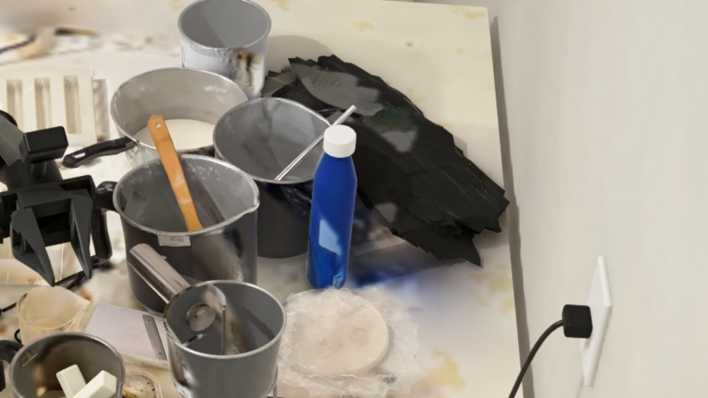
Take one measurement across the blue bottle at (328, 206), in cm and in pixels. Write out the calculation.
True size ~ 5.2 cm
Endpoints: (311, 205), (353, 209)
Size in pixels = sqrt((353 - 311)**2 + (209 - 205)**2) = 42 px
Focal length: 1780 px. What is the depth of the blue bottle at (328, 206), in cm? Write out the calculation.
Distance = focal length * true size / size in pixels = 1780 * 5.2 / 42 = 220.4 cm
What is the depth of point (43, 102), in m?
2.492
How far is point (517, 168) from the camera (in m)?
2.442
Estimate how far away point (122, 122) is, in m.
2.429
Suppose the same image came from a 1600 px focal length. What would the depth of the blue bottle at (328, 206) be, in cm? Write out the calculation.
Distance = focal length * true size / size in pixels = 1600 * 5.2 / 42 = 198.1 cm
